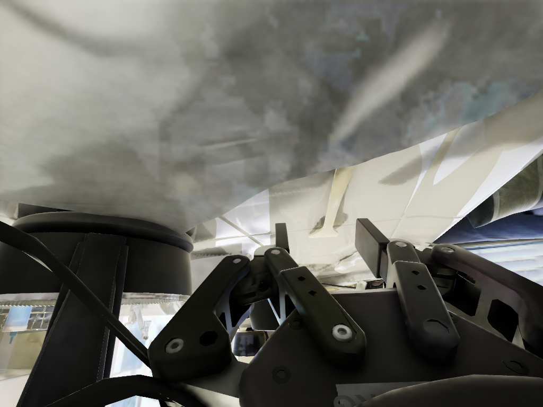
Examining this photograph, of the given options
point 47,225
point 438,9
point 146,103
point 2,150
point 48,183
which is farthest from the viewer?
point 47,225

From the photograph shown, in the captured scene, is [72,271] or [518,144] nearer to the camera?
[518,144]

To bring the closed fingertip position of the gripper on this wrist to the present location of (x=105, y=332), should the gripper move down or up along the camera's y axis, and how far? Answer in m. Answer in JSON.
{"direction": "down", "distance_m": 0.050}

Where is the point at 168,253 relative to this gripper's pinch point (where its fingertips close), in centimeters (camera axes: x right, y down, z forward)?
(-11.9, 2.1, 3.9)

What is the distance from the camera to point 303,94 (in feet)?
0.28

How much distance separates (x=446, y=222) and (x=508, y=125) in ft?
0.47

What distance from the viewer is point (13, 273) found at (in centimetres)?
15.6

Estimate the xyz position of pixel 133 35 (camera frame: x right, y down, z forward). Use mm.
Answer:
(-36, -44, 65)

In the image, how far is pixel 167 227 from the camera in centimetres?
21.0

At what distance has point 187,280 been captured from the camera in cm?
22.8

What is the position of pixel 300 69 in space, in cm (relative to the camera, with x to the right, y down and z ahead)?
(0.9, -4.0, 7.6)

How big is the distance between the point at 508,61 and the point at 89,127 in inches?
5.62

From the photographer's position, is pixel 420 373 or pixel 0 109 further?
pixel 0 109

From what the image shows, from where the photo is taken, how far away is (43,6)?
59mm

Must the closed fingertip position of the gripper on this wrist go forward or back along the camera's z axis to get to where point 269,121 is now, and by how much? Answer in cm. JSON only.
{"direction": "back", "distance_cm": 7.3}

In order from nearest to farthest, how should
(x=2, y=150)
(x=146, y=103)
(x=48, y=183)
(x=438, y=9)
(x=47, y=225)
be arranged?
(x=438, y=9) → (x=146, y=103) → (x=2, y=150) → (x=48, y=183) → (x=47, y=225)

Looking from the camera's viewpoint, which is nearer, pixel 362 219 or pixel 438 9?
pixel 438 9

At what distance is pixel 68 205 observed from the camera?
15.9cm

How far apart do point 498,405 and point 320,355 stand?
0.144ft

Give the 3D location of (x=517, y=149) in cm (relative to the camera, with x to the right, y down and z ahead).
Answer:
(12.3, -2.7, 12.5)

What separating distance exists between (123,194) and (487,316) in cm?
19.3

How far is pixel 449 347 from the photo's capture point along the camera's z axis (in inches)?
2.49

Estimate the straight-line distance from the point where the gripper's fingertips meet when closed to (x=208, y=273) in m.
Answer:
0.22

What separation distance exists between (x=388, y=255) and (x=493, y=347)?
0.05 m

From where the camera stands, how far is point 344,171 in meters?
0.14

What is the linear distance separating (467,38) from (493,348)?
8.6cm

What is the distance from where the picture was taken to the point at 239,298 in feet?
0.39
